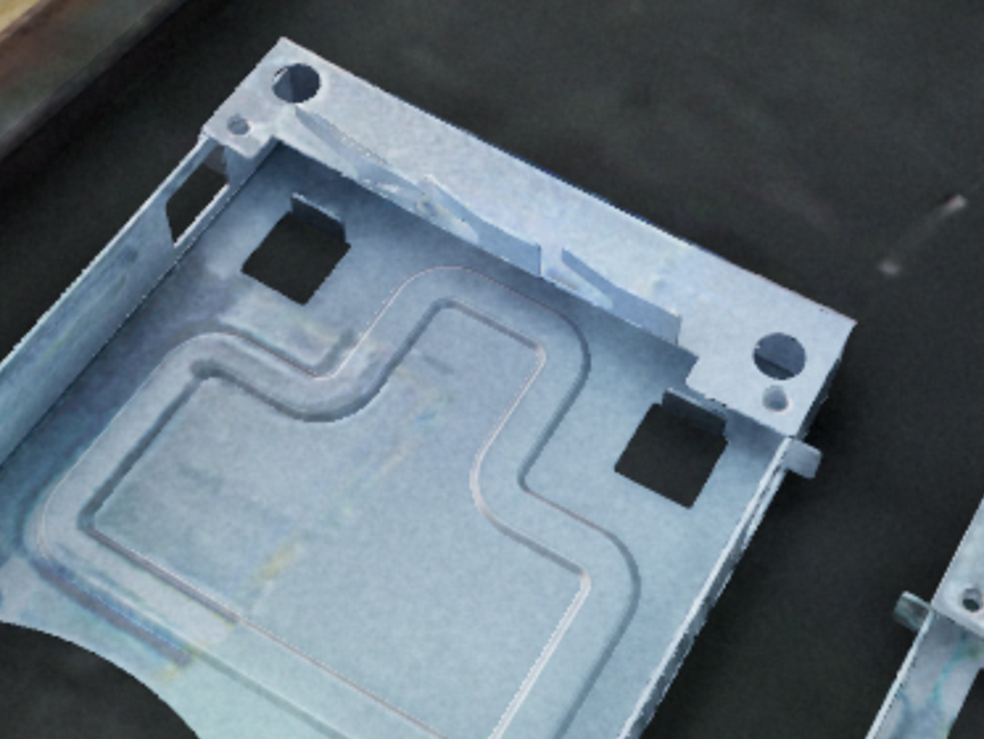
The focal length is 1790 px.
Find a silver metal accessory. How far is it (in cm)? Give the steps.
Position in the image: (494, 634)
Edges: (66, 290), (677, 669)
Apparent span = sqrt((677 - 66)^2 + (669 - 290)^2) = 719 px
Actual span: about 11.3 cm
Distance = focal length * actual span / apparent span = 1790 * 11.3 / 719 = 28.1 cm
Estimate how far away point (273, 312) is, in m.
0.305
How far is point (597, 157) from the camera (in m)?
0.327
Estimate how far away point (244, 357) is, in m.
0.298
